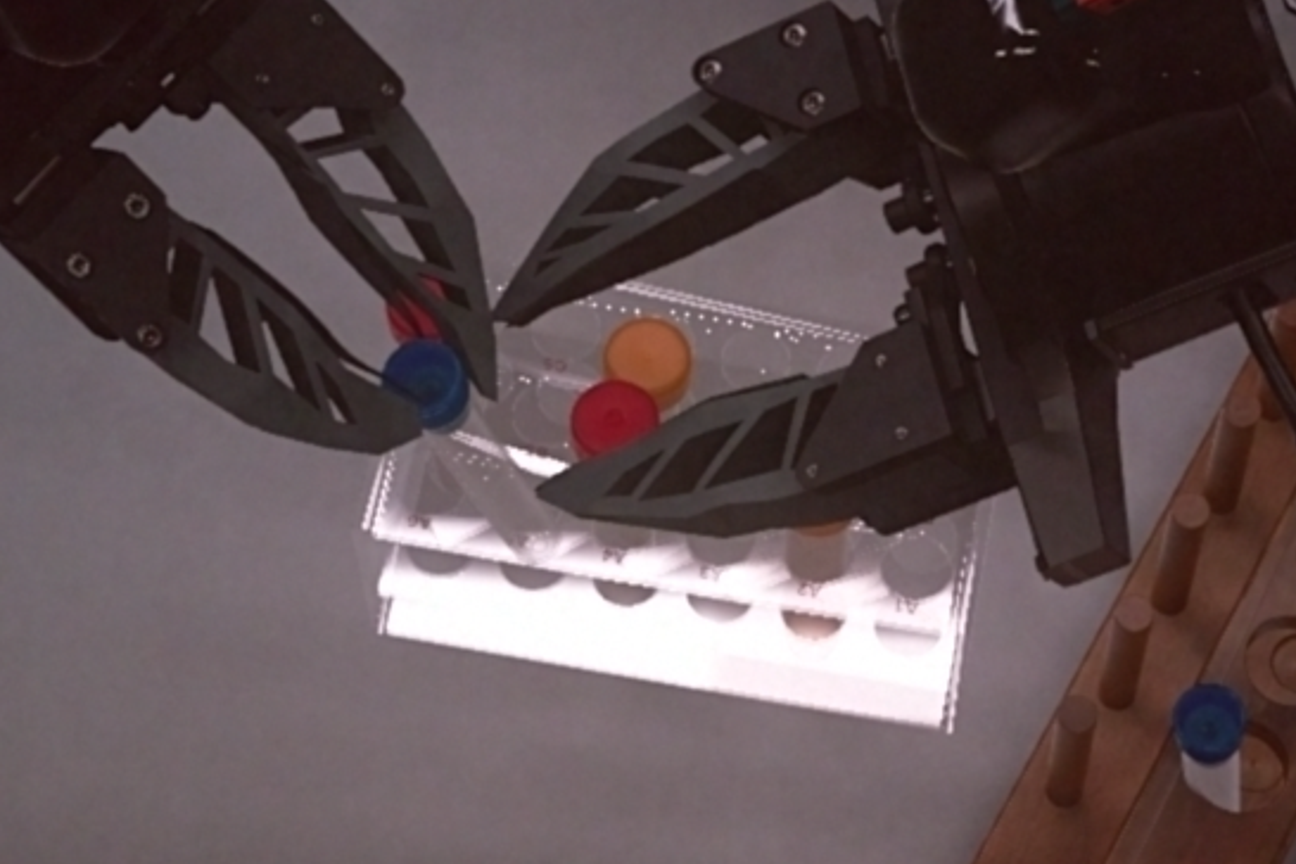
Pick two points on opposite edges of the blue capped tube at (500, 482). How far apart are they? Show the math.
True size ≈ 1.3 cm
Edge pixels: (473, 500), (522, 468)
Apparent size = √((522 − 473)² + (500 − 468)²) = 59 px
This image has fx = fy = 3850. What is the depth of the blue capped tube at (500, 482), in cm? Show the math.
Distance = focal length × true size / apparent size = 3850 × 1.3 / 59 = 84.8 cm
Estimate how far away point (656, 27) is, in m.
1.072
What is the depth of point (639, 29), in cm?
107.2
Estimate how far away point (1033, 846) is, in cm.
95.9
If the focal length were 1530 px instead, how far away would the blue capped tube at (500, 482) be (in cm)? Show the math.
Distance = focal length × true size / apparent size = 1530 × 1.3 / 59 = 33.7 cm
